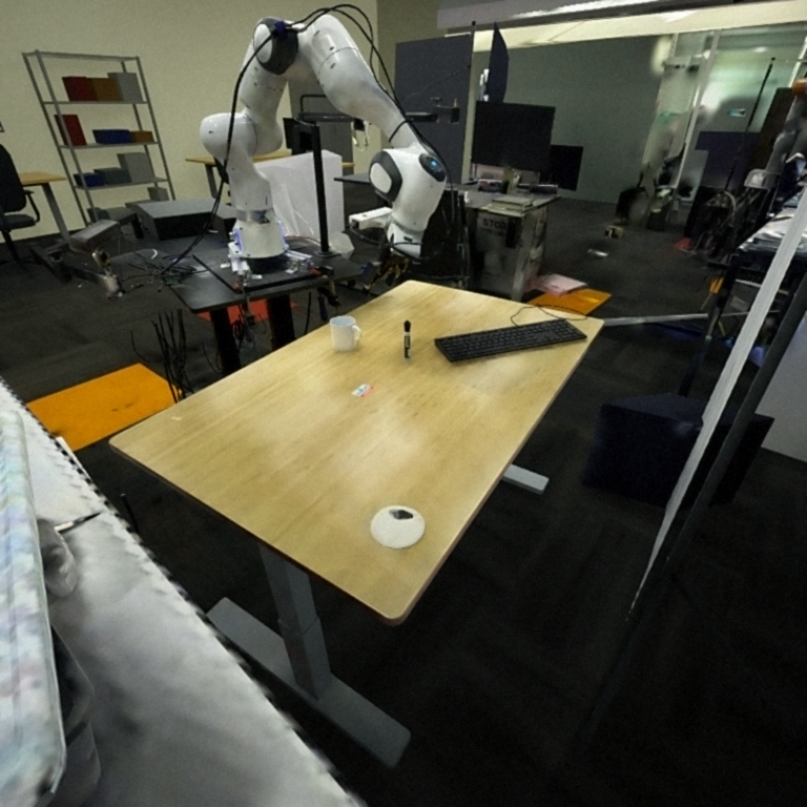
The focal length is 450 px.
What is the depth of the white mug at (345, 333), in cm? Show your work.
True size ≈ 10.5 cm
Edge pixels: (343, 316), (348, 350)
Size in pixels = sqrt((348 - 343)^2 + (350 - 316)^2) = 34 px
Distance from the camera = focal length * true size / size in pixels = 450 * 10.5 / 34 = 139.0 cm
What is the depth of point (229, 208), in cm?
197.5
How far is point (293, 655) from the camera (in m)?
1.114
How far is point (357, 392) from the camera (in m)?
1.130
